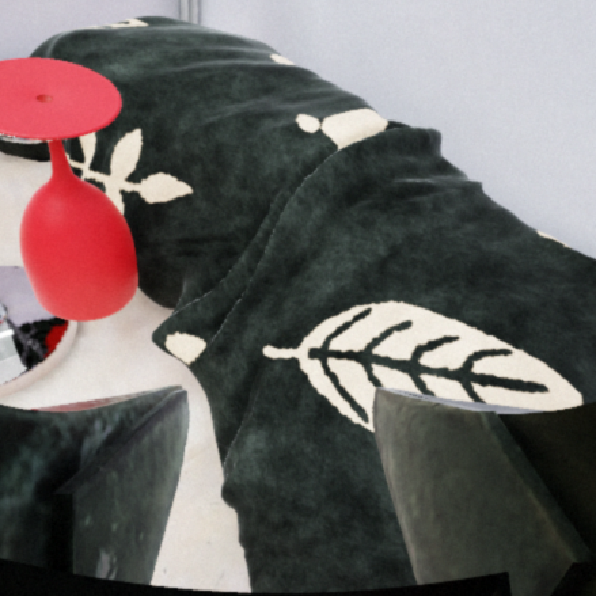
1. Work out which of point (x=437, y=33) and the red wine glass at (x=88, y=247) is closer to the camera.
The red wine glass at (x=88, y=247) is in front.
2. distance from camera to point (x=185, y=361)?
The depth is 31.5 cm.
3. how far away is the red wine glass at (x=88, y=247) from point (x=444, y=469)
It comes to 27.1 cm.
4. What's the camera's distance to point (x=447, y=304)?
Close to 27.4 cm.
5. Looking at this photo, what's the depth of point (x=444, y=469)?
Its depth is about 7.3 cm.
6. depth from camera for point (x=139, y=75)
Roughly 35.5 cm.
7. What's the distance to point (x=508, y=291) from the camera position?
The camera is 29.3 cm from point (x=508, y=291).
